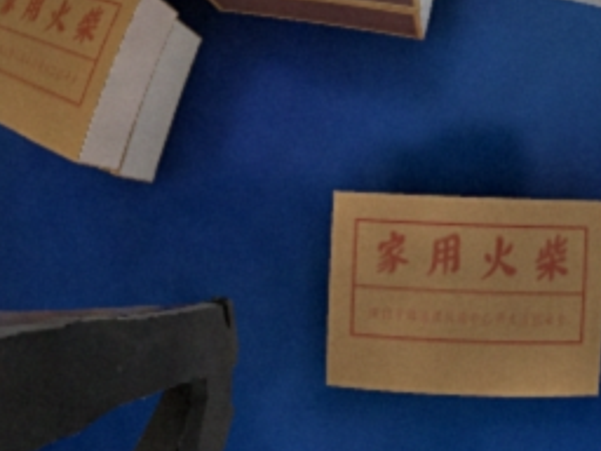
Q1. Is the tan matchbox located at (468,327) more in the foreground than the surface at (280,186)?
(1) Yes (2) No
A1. 1

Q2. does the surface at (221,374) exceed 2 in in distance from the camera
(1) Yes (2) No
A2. 1

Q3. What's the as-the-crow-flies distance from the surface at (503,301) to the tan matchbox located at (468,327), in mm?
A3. 8 mm

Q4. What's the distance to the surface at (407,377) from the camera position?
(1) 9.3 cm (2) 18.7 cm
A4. 1

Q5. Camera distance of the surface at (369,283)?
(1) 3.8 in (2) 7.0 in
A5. 1

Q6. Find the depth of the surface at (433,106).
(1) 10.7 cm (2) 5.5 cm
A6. 1

